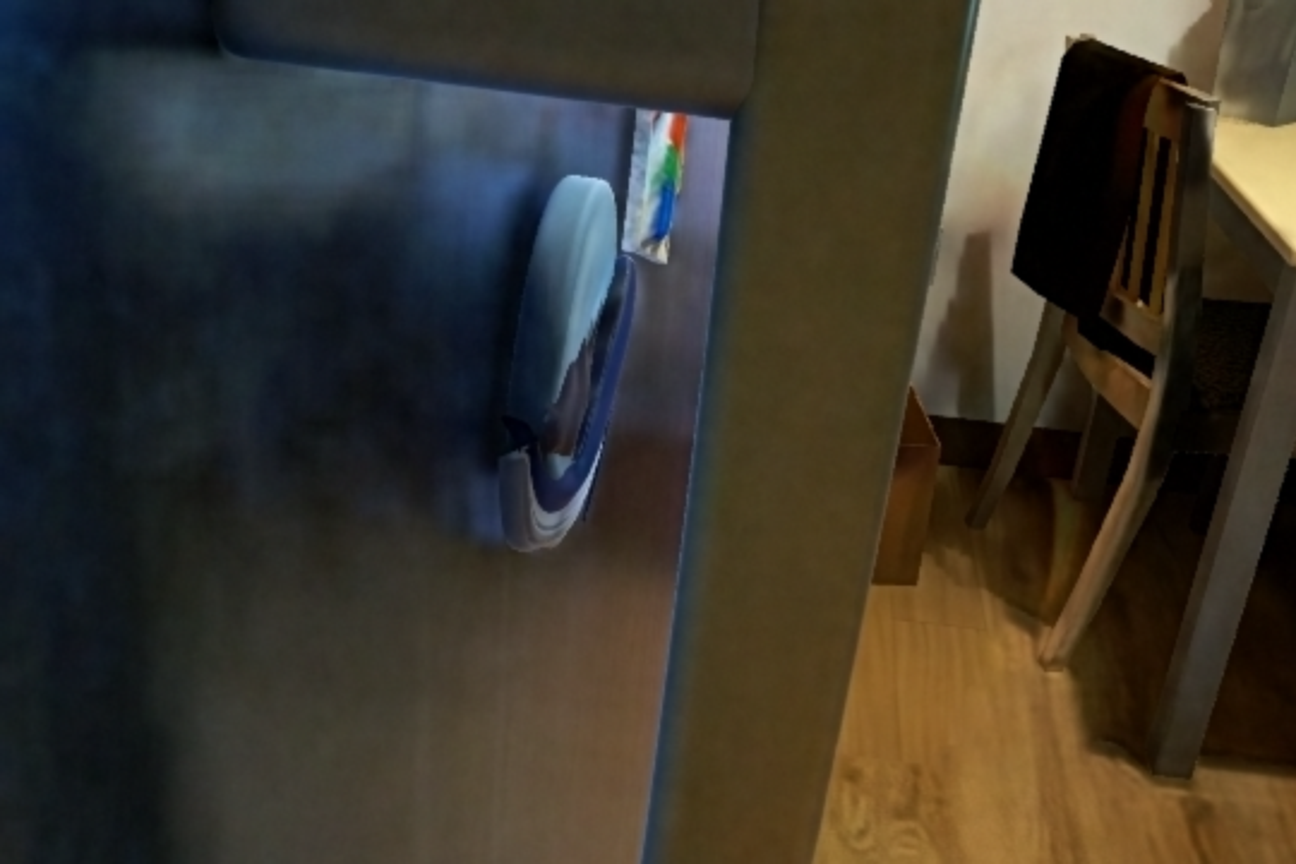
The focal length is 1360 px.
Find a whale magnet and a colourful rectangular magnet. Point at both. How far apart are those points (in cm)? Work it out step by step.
Whale magnet: at (577, 224), depth ~ 23.4 cm
Colourful rectangular magnet: at (644, 226), depth ~ 34.5 cm
Gap across the image ~ 1.6 cm
Depth gap = 34.5 - 23.4 = 11.1 cm
Total distance = sqrt(gap across the image**2 + depth gap**2) = sqrt(1.6**2 + 11.1**2) = 11.2 cm
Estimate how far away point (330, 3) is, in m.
0.108
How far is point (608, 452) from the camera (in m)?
0.390
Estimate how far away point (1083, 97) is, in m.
1.893
